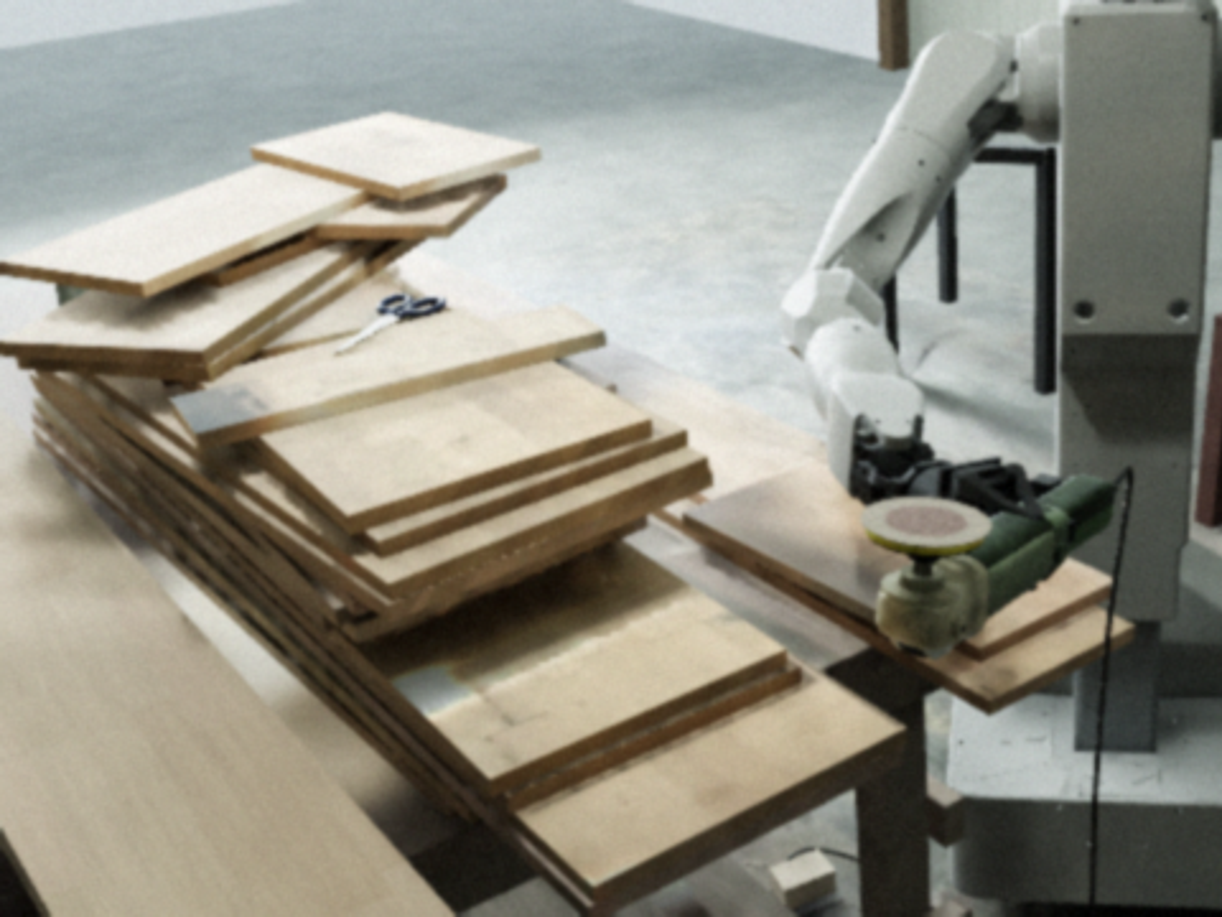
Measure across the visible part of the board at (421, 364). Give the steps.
Real span ≈ 41.3 cm
Endpoints: (181, 425), (593, 322)
Span in the image = √((593 − 181)² + (425 − 322)²) = 425 px
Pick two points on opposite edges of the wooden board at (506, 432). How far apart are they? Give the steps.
Real span ≈ 30.5 cm
Endpoints: (298, 487), (625, 402)
Span in the image = √((625 − 298)² + (487 − 402)²) = 338 px
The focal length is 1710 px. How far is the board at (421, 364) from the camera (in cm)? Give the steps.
Depth = focal length × real span / span in the image = 1710 × 41.3 / 425 = 166.2 cm
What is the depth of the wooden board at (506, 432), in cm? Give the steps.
Depth = focal length × real span / span in the image = 1710 × 30.5 / 338 = 154.3 cm
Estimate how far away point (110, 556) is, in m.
1.789
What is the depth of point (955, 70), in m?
2.174
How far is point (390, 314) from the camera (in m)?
1.843
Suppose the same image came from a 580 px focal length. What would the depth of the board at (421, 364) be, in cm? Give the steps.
Depth = focal length × real span / span in the image = 580 × 41.3 / 425 = 56.4 cm
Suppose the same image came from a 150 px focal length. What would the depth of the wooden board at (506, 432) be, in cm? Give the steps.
Depth = focal length × real span / span in the image = 150 × 30.5 / 338 = 13.5 cm
